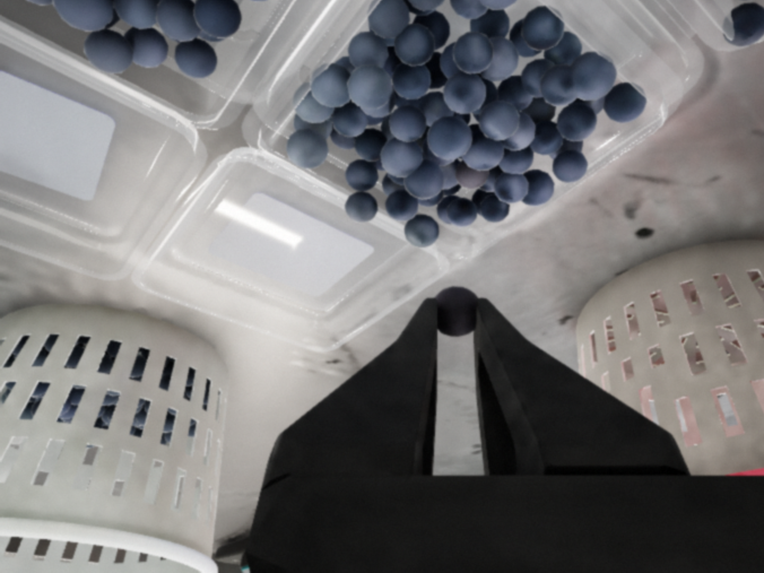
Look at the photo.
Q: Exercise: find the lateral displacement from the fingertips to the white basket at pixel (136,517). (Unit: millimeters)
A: 147 millimeters to the left
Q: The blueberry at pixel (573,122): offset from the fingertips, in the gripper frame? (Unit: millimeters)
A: 42 millimeters to the right; 30 millimeters up; 68 millimeters forward
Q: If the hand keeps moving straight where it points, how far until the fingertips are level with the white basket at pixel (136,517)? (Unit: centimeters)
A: 4.4 centimeters
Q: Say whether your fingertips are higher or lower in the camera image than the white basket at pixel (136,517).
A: higher
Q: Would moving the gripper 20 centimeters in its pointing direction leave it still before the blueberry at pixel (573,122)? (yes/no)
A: no
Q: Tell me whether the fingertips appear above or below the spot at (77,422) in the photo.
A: above
